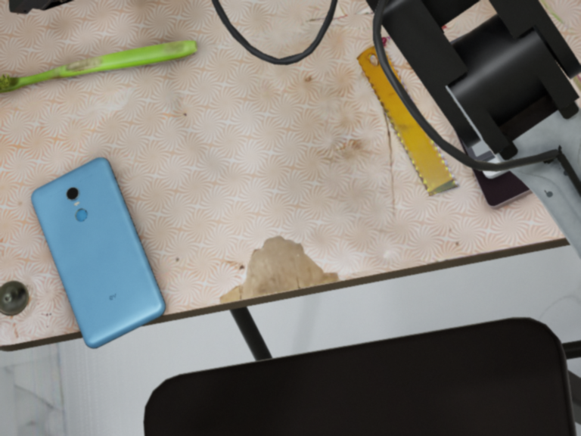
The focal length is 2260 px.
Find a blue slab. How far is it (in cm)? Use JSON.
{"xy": [107, 263], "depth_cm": 186.1}
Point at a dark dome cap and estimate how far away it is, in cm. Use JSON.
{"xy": [17, 298], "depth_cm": 188.2}
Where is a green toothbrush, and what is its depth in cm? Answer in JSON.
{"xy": [144, 54], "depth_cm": 190.2}
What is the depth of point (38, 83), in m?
1.938
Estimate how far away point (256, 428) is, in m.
2.065
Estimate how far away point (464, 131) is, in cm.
144.9
